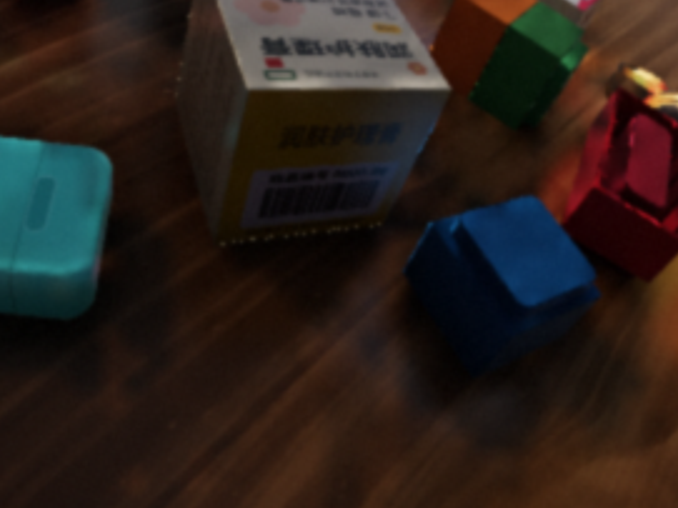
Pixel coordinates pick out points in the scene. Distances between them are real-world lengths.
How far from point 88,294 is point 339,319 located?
0.054 metres

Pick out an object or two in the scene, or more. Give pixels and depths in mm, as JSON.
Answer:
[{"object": "blue toy brick", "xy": [511, 259], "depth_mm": 137}]

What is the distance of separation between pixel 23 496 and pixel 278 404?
53 mm

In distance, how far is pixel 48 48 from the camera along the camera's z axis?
172 mm

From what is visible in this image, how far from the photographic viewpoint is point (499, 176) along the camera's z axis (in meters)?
0.191

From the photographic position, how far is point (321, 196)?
146 millimetres

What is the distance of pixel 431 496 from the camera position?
124mm

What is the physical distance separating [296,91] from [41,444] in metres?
0.079

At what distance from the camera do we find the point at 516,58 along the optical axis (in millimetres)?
193

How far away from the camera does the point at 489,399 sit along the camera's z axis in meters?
0.142

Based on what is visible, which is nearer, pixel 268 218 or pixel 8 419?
pixel 8 419

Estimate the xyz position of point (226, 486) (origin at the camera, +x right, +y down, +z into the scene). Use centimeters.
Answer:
(-2.2, 4.2, 11.5)

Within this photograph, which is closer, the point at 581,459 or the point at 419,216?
the point at 581,459

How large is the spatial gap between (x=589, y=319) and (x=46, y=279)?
131 mm

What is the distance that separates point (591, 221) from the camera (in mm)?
170

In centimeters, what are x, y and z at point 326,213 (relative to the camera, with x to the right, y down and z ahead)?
(-0.3, -0.9, 15.3)

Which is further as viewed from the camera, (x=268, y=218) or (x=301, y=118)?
(x=268, y=218)

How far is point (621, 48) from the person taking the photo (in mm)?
281
